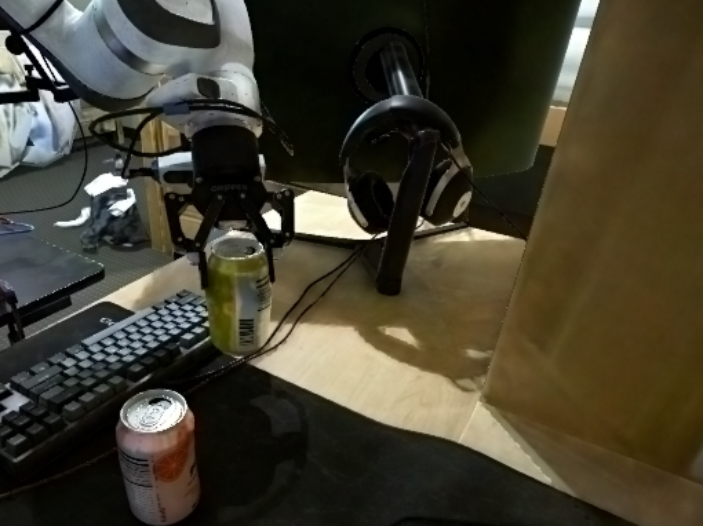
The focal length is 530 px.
will need to grip the yellow can at (226, 291), how wide is it
(Unit: cm)
7.1 centimetres.
Could you tell me the width of the pink can at (160, 445)? (Unit: cm)
6.4 centimetres.
the headphones at (371, 194) or the yellow can at (226, 291) nearer to camera
The yellow can.
What is the maximum extent of the yellow can at (226, 291)? (Unit: cm)
13.0 centimetres.
